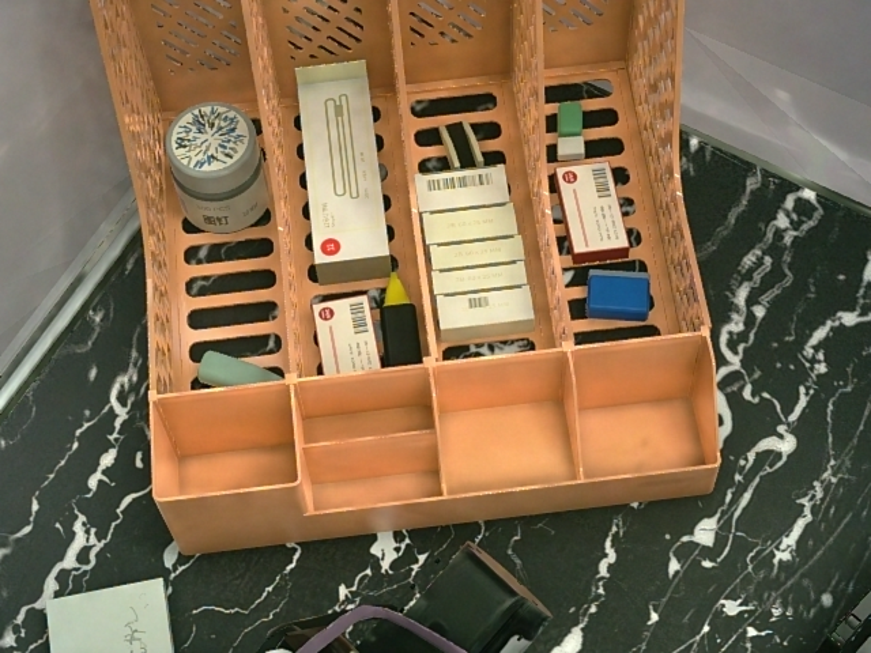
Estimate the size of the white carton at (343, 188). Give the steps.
Actual span ≈ 15.1 cm
Edges: (328, 63), (355, 281)
Apparent span = √((355 - 328)² + (281 - 63)²) = 220 px
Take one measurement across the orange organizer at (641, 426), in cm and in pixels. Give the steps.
Actual span ≈ 34.4 cm
Edges: (147, 276), (685, 213)
Apparent span = √((685 - 147)² + (276 - 213)²) = 542 px
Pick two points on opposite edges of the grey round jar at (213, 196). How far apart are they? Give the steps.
Actual span ≈ 5.8 cm
Edges: (181, 204), (267, 183)
Apparent span = √((267 - 181)² + (204 - 183)²) = 89 px
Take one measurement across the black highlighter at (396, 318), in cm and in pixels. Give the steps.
Actual span ≈ 2.4 cm
Edges: (380, 321), (417, 316)
Apparent span = √((417 - 380)² + (321 - 316)²) = 37 px
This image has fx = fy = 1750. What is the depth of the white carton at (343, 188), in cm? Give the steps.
Depth = focal length × actual span / apparent span = 1750 × 15.1 / 220 = 120.1 cm
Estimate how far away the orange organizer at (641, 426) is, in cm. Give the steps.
Depth = focal length × actual span / apparent span = 1750 × 34.4 / 542 = 111.1 cm
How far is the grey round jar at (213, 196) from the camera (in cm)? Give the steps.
Depth = focal length × actual span / apparent span = 1750 × 5.8 / 89 = 114.0 cm
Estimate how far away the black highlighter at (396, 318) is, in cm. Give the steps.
Depth = focal length × actual span / apparent span = 1750 × 2.4 / 37 = 113.5 cm
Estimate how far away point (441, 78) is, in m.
1.20
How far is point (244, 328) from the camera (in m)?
1.12
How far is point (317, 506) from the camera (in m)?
1.07
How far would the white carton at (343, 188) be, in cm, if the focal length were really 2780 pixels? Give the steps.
Depth = focal length × actual span / apparent span = 2780 × 15.1 / 220 = 190.8 cm
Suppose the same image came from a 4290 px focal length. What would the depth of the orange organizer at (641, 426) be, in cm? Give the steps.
Depth = focal length × actual span / apparent span = 4290 × 34.4 / 542 = 272.3 cm
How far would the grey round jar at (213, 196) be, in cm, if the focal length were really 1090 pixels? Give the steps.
Depth = focal length × actual span / apparent span = 1090 × 5.8 / 89 = 71.0 cm
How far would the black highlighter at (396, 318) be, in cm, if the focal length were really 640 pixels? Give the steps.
Depth = focal length × actual span / apparent span = 640 × 2.4 / 37 = 41.5 cm
